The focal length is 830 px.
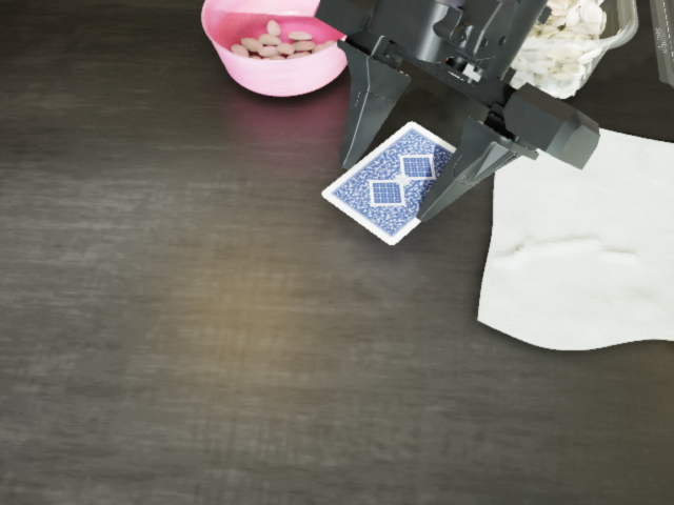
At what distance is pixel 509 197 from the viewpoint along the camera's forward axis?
55.6 cm

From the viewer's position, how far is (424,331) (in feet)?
1.642

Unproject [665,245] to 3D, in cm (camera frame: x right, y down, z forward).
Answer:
(20.7, -0.4, 52.6)

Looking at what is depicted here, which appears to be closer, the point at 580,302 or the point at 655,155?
the point at 580,302

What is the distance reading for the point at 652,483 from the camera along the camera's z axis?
0.438 m

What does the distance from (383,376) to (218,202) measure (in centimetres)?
17.4

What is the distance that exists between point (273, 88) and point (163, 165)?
0.322 feet

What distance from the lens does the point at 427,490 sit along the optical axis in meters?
0.442

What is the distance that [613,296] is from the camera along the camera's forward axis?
0.505m

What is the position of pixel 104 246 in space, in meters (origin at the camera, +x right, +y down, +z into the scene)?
(-0.154, -0.004, 0.553)

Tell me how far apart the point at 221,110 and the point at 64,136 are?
0.384ft

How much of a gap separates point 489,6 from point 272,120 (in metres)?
0.236

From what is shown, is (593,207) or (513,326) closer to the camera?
(513,326)

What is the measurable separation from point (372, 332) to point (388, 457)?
79mm

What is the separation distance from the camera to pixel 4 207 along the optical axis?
578mm

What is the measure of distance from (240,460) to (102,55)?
371 mm

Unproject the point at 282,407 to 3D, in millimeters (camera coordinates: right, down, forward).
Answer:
(-31, 89, 476)

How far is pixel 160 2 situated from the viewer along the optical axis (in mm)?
707

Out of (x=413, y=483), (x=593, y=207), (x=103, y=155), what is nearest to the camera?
(x=413, y=483)

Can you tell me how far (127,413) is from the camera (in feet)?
1.570

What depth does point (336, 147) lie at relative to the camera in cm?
59.5

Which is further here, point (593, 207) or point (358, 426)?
point (593, 207)

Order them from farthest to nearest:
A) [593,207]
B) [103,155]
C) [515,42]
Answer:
[103,155] > [593,207] > [515,42]
